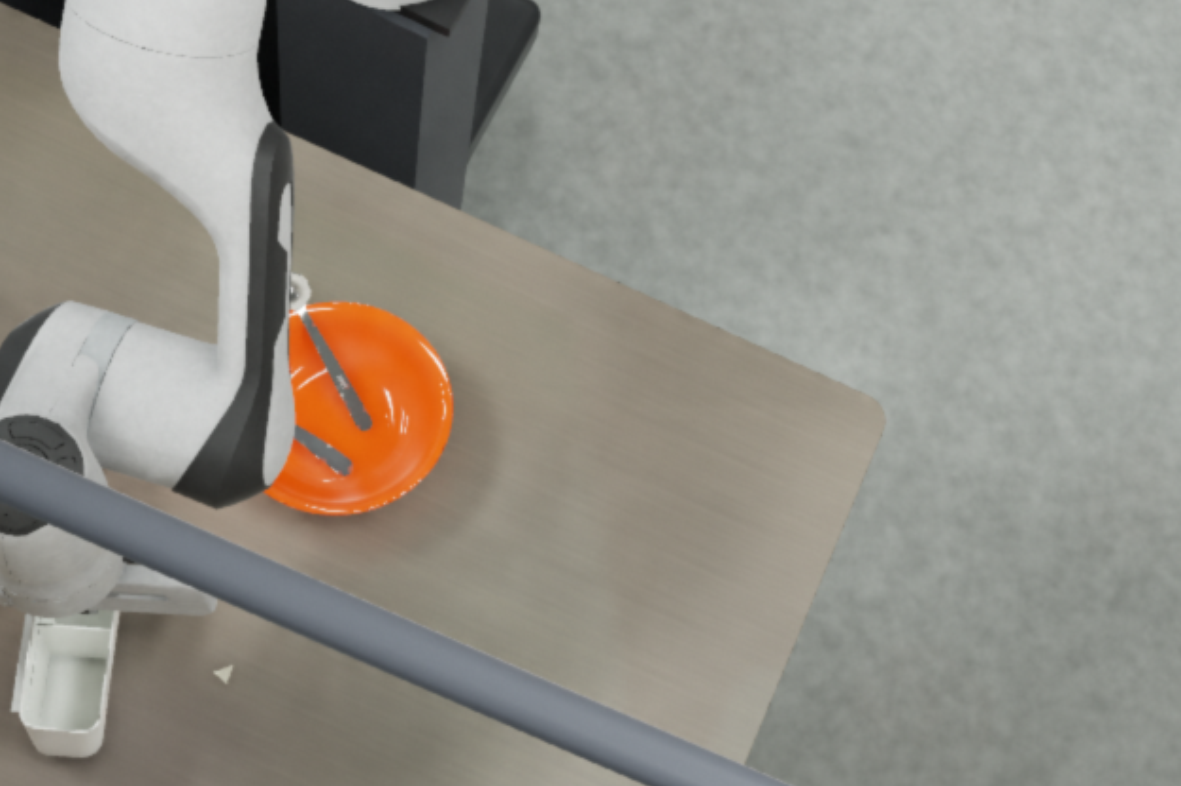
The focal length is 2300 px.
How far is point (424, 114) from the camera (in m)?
2.080
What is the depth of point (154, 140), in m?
1.332
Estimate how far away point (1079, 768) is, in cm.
261.7
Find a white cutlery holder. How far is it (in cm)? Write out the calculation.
Location: (85, 645)
Opposite edges: (17, 674), (109, 686)
Size in the image = sqrt((109 - 17)^2 + (686 - 674)^2) = 93 px
True size: about 6.3 cm
Depth = focal length * true size / size in the image = 2300 * 6.3 / 93 = 155.8 cm
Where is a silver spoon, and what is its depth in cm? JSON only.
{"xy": [350, 403], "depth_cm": 178.5}
